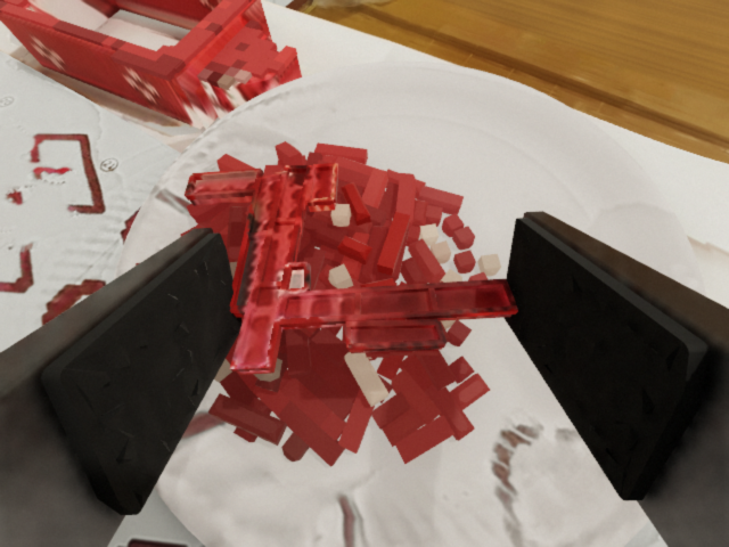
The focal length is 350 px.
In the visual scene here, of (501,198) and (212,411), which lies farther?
(501,198)

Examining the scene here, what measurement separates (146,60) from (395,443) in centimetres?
16.9

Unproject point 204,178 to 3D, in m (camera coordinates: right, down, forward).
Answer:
(-0.044, -0.026, 0.098)

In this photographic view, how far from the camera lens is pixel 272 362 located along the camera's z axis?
0.07m

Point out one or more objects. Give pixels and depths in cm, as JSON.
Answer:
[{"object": "small beige block", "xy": [368, 380], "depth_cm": 9.8}, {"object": "small red block", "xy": [404, 187], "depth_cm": 12.6}]

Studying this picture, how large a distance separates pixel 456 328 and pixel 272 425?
2.37 inches

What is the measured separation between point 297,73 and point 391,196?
0.254ft

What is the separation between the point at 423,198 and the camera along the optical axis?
13.0 centimetres

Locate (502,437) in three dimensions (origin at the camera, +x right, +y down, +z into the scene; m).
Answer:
(0.040, 0.047, 0.101)

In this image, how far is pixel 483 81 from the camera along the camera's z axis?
0.14m

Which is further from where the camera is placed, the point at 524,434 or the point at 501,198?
the point at 501,198

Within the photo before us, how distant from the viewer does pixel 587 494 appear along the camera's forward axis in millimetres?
88

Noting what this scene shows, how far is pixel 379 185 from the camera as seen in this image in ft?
0.42

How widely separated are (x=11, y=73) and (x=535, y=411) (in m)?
0.29

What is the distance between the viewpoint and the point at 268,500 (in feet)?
0.31

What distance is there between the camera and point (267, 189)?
95mm

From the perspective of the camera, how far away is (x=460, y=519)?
3.65 inches

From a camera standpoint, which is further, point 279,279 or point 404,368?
point 404,368
